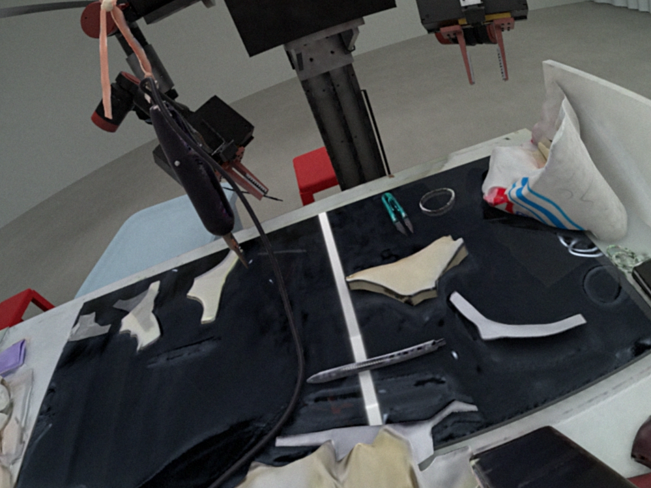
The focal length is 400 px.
[request] Determine the distance from the white plastic bag at 560,184 to the black cable at 273,259. In m, please. Tell me briefly.
[reply] Straight line: 0.333 m.
[request] Quick one: depth of the black cable at 273,259? In m, please. Tell me briefly.
[reply] Around 0.432 m.
[request] distance camera the spot at 471,461
In m, please. Tell me briefly.
[reply] Depth: 0.268 m.
[request] Do you think the spot at 494,369 or the white plastic bag at 560,184 is closer to the camera? Tell me briefly.
[reply] The nearer one is the spot at 494,369.
[request] the spot at 246,16 vs the spot at 361,143, which is further away
Tell me briefly.
[reply] The more distant is the spot at 361,143.
[request] From this vantage point, how far off is the spot at 344,320? In m, please. Tell me briefly.
[reply] About 0.439 m from the camera.
[request] Work out which of the spot at 442,419 and the spot at 236,316 is closer to the camera. Tell me briefly.
[reply] The spot at 442,419 is nearer.
[request] Estimate the true distance between the spot at 494,369 and the spot at 236,316. In m, please. Tell me briefly.
[reply] Estimated: 0.321 m.
